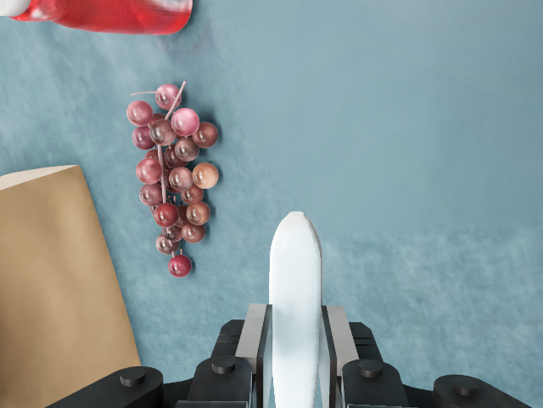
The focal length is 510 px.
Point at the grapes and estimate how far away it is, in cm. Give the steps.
Pixel: (155, 193)
Endpoints: (166, 84), (190, 242)
Size in the image = sqrt((190 - 166)^2 + (242 - 84)^2) = 160 px
Physical size: about 12.7 cm
Distance from the camera = focal length * physical size / size in the image = 510 * 12.7 / 160 = 40.5 cm
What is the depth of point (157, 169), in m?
0.38
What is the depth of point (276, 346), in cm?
15.8
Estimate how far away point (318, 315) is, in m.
0.15
